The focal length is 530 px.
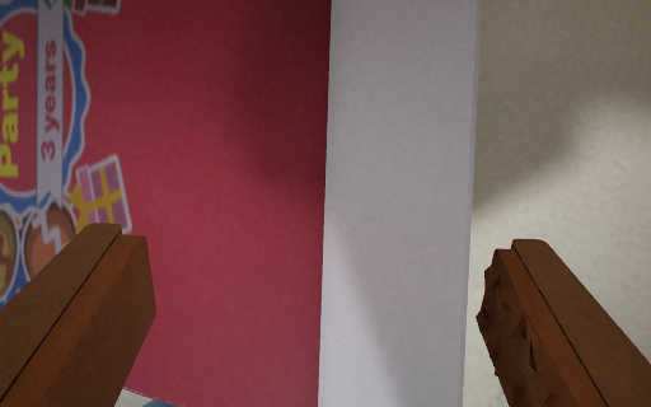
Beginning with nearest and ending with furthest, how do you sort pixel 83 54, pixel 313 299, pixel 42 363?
pixel 42 363, pixel 313 299, pixel 83 54

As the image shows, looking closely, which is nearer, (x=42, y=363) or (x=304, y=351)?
(x=42, y=363)

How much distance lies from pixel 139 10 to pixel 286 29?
3.6 cm

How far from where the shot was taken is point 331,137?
85 mm

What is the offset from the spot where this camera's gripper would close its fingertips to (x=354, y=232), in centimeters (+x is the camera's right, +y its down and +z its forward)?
(0.5, -0.6, 0.9)

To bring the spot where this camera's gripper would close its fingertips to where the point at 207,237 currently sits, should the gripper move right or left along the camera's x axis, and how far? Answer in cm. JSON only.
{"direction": "left", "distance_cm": 2.1}

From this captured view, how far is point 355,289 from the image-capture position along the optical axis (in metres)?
0.074

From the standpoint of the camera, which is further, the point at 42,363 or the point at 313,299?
the point at 313,299

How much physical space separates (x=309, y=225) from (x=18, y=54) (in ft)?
0.307

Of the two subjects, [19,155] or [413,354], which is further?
[19,155]

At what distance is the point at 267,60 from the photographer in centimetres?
9.2

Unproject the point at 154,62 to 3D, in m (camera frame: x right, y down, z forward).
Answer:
(-0.034, -0.028, 0.104)

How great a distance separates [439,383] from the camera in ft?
0.172

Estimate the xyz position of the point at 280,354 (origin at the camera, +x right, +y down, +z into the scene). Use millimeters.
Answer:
(-8, 27, 93)

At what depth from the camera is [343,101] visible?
8.0cm

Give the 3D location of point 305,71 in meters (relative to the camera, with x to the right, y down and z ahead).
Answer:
(-0.003, -0.022, 0.089)

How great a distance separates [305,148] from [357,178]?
0.018 m

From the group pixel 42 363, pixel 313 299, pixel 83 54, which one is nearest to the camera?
pixel 42 363

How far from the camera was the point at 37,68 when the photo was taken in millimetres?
126

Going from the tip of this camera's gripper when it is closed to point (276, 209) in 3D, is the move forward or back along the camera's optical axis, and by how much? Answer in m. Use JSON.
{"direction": "forward", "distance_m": 0.026}

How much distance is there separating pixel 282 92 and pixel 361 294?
0.039 meters

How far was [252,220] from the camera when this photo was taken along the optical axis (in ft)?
0.311

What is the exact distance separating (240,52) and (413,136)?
48 mm

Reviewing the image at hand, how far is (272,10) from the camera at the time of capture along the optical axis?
9.1 cm

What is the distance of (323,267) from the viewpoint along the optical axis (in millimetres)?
88

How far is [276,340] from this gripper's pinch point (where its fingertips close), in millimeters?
32

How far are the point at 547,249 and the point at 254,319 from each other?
0.175ft
